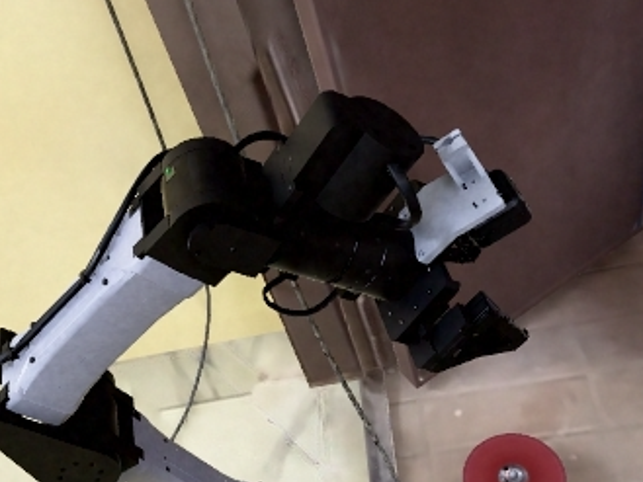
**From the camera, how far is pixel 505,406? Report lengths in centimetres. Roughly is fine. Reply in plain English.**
It's 109 centimeters away.

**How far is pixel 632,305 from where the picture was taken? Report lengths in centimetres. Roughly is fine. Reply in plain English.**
It's about 115 centimeters away.

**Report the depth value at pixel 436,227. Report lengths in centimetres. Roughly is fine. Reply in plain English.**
Around 62 centimeters.

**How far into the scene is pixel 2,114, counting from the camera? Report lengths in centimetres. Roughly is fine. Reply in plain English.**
Its depth is about 104 centimeters.

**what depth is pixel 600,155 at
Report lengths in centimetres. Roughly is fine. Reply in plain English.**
Estimated at 105 centimeters.

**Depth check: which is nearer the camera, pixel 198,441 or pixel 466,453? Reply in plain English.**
Should be pixel 466,453.

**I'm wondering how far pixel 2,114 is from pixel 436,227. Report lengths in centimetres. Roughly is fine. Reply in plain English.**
My estimate is 64 centimeters.

